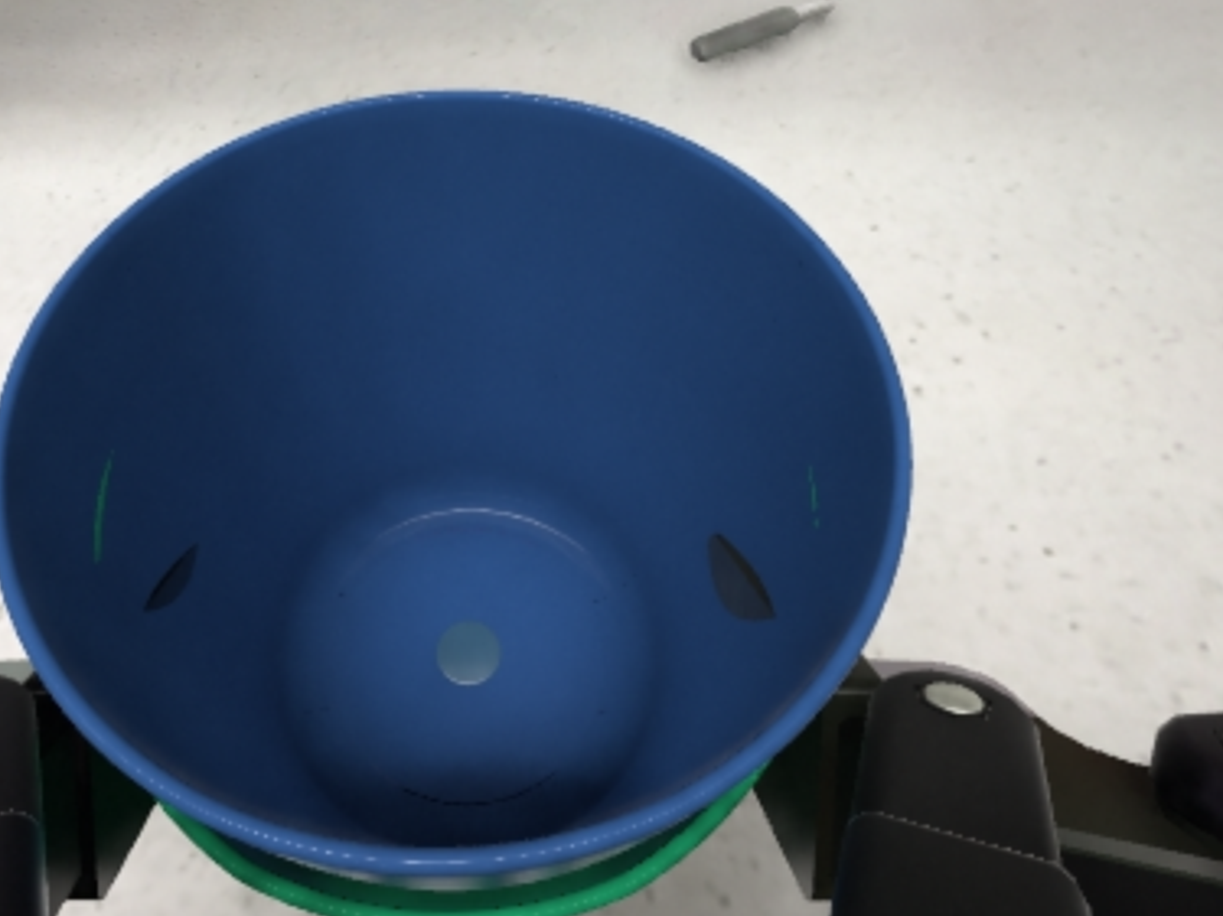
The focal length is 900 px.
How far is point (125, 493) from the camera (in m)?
0.09
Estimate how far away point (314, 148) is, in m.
0.10
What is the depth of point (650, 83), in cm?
31.8
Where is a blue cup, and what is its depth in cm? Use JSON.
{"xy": [373, 666], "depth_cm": 13.1}
